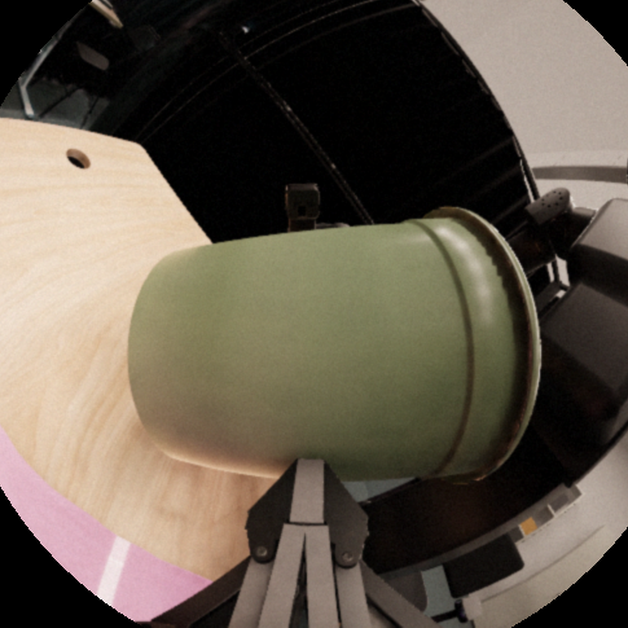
The fingertips would draw level with the spot at (157, 241) after a forward move of 25.6cm.
To point right at the green plastic bin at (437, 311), I need to shift 5.4cm right and 8.1cm up.
For the tool tip to get to the spot at (562, 356), move it 27.4cm right, 0.4cm up and 10.2cm forward.
In the wrist camera image, pointing straight at the spot at (157, 241) requires the gripper to move up.
The spot at (337, 238) sits 12.4cm from the gripper's fingertips.
The side-to-side move that centers the gripper on the spot at (157, 241) is 25.4cm left.
